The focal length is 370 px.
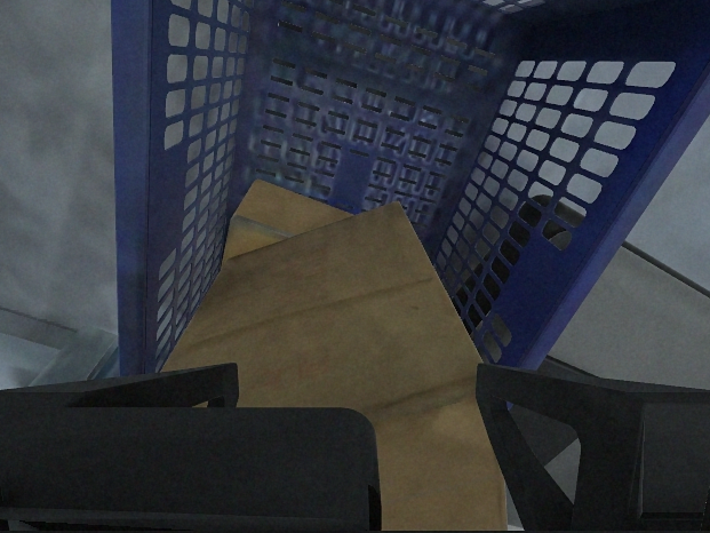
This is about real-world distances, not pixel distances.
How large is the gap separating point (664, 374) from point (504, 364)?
0.27 meters

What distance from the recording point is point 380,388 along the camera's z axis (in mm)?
171

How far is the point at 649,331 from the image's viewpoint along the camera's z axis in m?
0.41

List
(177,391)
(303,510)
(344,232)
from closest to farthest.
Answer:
1. (303,510)
2. (177,391)
3. (344,232)

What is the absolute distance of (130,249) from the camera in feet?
0.81

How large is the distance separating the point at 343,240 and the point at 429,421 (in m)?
0.19

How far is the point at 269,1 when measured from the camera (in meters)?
0.40

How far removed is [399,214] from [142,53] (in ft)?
0.71

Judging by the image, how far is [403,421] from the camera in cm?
15.5

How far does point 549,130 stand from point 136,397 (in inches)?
15.44

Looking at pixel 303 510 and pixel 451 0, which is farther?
pixel 451 0

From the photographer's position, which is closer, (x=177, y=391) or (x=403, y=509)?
(x=177, y=391)

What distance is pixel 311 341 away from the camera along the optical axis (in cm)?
21.3

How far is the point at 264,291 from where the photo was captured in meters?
0.28

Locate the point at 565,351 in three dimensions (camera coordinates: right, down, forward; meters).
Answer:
(0.241, 0.098, 0.422)

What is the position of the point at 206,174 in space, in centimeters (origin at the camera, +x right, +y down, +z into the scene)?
(-14.3, -8.9, 35.9)

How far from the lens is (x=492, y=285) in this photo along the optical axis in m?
0.48
